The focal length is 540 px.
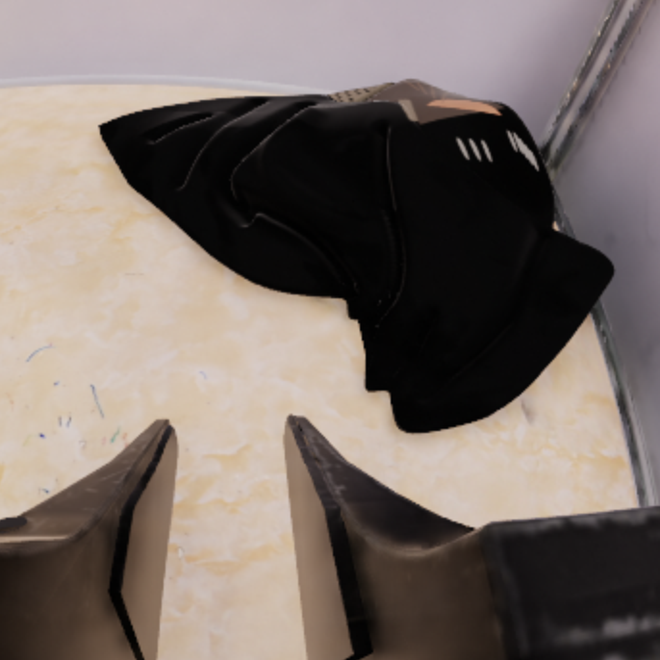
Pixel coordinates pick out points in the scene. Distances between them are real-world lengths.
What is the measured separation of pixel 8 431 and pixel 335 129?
0.302m

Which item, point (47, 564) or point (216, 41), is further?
point (216, 41)

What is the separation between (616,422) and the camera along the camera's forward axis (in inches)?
14.60

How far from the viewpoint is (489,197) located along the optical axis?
14.72 inches

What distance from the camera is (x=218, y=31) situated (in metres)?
0.496

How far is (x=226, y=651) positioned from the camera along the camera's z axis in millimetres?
229

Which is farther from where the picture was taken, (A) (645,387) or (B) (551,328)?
(A) (645,387)

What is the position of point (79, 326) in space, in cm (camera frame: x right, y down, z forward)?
(-15.9, -0.6, 31.9)

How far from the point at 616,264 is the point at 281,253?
0.360 m

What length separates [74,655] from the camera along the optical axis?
5.6cm

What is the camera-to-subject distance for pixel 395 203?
36.9cm

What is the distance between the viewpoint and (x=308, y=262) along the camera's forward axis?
36.1cm

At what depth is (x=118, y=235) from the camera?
37.0cm

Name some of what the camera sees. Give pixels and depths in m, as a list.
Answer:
- black shirt (445, 216): 0.361 m

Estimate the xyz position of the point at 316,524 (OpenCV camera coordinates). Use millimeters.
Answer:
(-2, 34, 91)

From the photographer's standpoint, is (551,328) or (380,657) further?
(551,328)

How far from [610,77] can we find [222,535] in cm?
58.5

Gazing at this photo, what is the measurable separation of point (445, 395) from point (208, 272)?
0.179m
